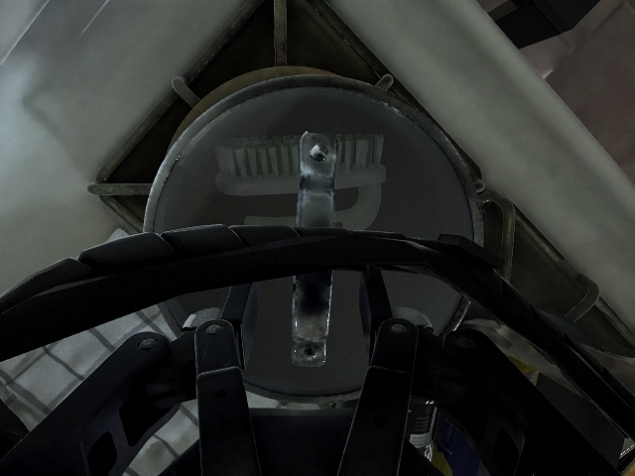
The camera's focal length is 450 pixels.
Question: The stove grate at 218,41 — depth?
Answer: 32.3 centimetres

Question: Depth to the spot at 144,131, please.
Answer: 33.9 centimetres

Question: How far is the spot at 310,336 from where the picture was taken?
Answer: 19.9 centimetres

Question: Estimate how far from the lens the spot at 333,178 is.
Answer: 20.2 centimetres

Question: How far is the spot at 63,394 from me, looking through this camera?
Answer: 38.3 centimetres

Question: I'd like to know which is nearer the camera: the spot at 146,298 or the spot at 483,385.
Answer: the spot at 146,298

